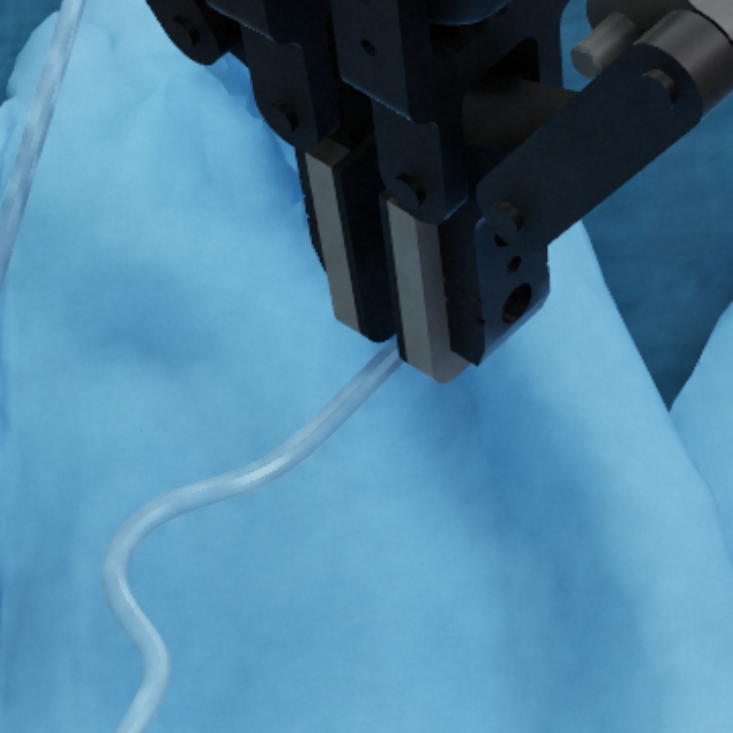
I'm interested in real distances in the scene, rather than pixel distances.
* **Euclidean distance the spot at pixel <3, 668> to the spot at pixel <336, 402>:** 0.132 metres
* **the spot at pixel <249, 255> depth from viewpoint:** 0.644 metres
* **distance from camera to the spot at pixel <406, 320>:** 0.490 metres
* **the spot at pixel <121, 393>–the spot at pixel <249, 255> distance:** 0.035 metres
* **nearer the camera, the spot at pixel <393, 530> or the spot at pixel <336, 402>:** The spot at pixel <336, 402>
